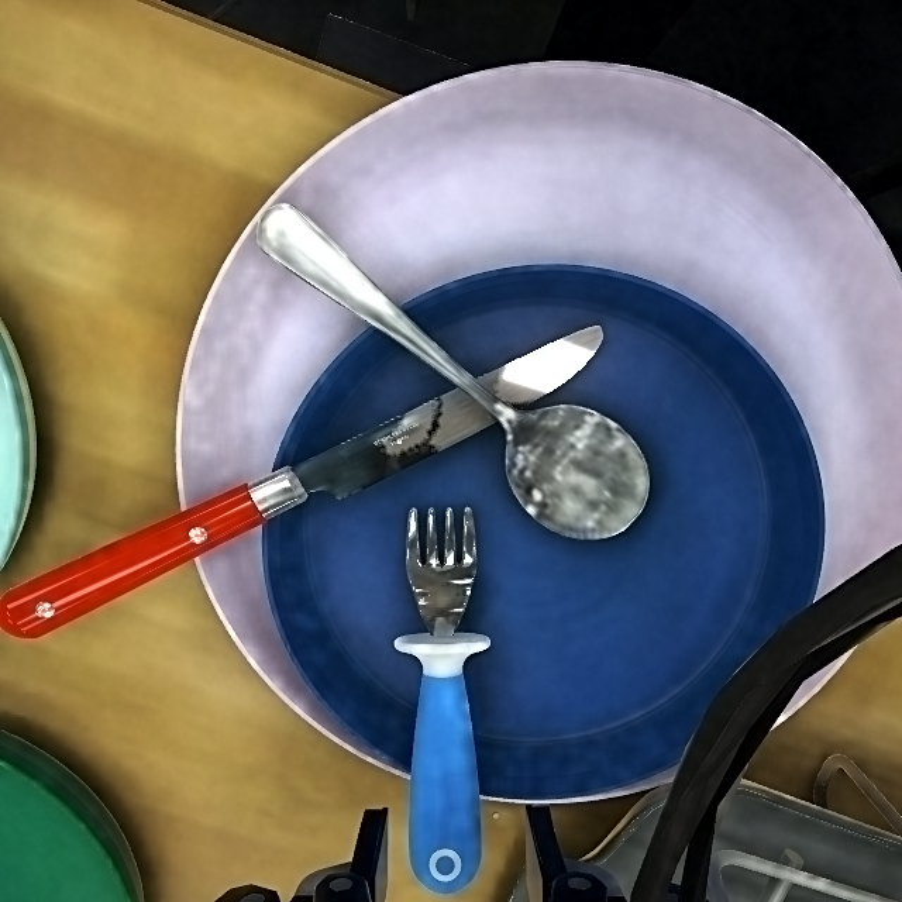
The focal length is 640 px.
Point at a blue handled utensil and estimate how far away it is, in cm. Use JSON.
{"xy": [453, 761], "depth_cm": 21.2}
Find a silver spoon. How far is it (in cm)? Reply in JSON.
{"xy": [550, 455], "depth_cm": 22.2}
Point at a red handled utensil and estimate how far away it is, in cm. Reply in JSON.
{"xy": [209, 517], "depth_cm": 19.7}
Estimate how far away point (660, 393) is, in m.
0.22
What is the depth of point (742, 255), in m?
0.21
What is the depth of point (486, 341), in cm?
21.8
